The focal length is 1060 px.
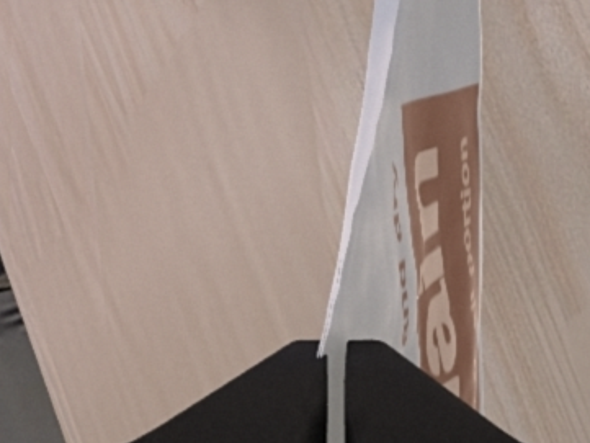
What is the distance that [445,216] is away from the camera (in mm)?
107

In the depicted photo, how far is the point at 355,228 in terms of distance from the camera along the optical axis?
7.6cm

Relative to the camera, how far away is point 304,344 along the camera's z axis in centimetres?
7.6

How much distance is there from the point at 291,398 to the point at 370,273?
1.10 inches

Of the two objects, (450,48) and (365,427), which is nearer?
(365,427)

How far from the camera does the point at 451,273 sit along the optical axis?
4.26 inches

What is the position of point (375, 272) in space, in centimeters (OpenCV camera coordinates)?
(0.6, 0.4, 8.5)

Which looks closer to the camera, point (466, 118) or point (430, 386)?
point (430, 386)

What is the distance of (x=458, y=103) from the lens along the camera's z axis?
0.107 m

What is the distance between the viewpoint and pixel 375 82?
0.068 m

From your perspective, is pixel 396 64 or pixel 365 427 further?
pixel 396 64

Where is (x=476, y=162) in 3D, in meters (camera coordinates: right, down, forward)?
(0.019, -0.006, 0.113)

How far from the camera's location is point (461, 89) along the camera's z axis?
0.108 metres

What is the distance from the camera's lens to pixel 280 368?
0.066m

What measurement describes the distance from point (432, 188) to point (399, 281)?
0.051 ft

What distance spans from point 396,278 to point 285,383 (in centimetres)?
3.1

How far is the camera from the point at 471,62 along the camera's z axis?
10.9 cm

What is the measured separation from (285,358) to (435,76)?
43 millimetres

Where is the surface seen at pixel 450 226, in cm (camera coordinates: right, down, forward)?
(1.6, 0.1, 10.8)
